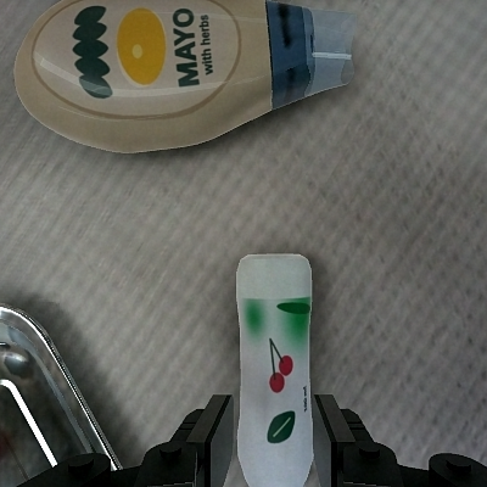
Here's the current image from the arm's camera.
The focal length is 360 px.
**Identify whether the mayonnaise bottle at (112, 57) is left or right of the gripper in the image.
[A] right
[B] left**
[B] left

**Say whether pixel (371, 423) is less than 4.8 cm from the pincer tips.
[A] No
[B] Yes**
[A] No

**What distance lies between pixel (259, 130) and the tips of the gripper?
[A] 7.1 cm
[B] 1.6 cm
[C] 3.4 cm
[D] 14.7 cm**
[D] 14.7 cm

